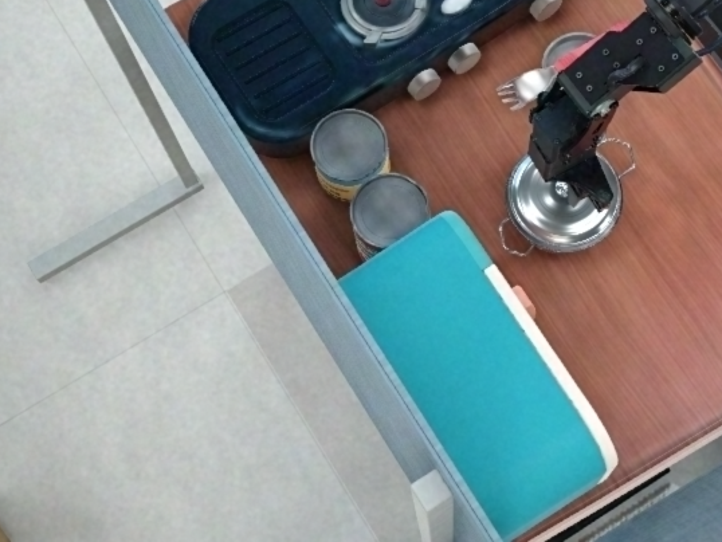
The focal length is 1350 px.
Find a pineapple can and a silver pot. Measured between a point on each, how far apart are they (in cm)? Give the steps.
Pineapple can: pixel (334, 154), depth ≈ 113.4 cm
Silver pot: pixel (572, 248), depth ≈ 112.4 cm
Offset across the image ≈ 21.3 cm
Depth offset = 113.4 − 112.4 = 1.0 cm
Distance = √(offset across the image² + depth offset²) = √(21.3² + 1.0²) = 21.3 cm
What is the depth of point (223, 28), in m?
1.180
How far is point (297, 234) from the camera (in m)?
0.851
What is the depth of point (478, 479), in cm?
95.0
